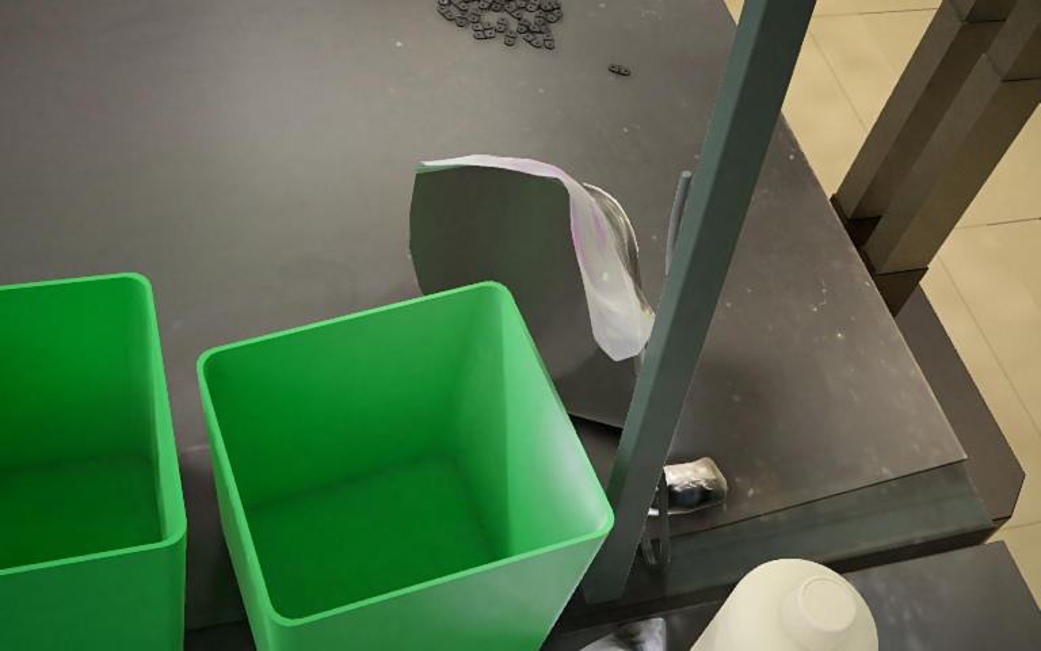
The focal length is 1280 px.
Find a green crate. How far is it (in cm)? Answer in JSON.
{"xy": [384, 536], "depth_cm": 93.2}
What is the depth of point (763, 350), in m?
1.099
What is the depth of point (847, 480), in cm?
103.5
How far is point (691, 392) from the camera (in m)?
1.060
